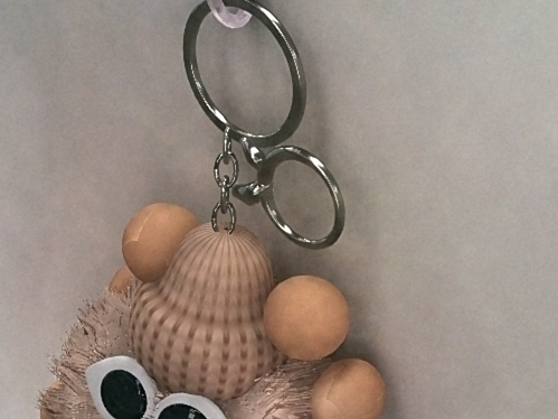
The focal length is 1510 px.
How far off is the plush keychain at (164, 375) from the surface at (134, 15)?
7.5 centimeters

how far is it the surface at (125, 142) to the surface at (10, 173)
5.9 centimeters

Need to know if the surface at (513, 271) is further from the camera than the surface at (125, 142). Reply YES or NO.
NO

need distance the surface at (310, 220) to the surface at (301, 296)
2.1 centimeters

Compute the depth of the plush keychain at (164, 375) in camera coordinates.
29.8 centimeters

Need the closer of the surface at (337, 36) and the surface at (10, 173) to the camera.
The surface at (337, 36)

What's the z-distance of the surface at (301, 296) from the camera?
28.8 centimeters

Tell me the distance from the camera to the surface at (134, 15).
31.3 centimeters

